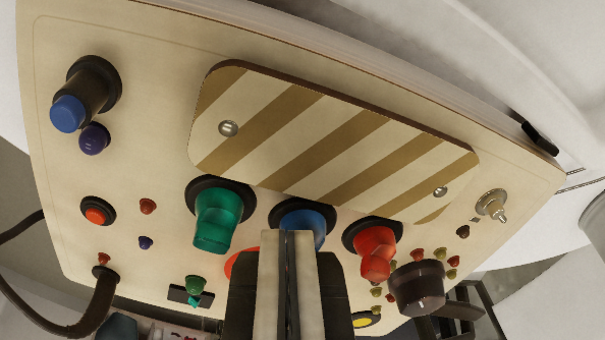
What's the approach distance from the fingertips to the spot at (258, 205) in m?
0.016m
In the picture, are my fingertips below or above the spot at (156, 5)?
below
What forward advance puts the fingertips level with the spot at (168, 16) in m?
0.008m
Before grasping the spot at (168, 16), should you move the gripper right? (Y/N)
N
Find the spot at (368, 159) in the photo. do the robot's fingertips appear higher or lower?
lower
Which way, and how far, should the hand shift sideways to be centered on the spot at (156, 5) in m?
left: 0.029m
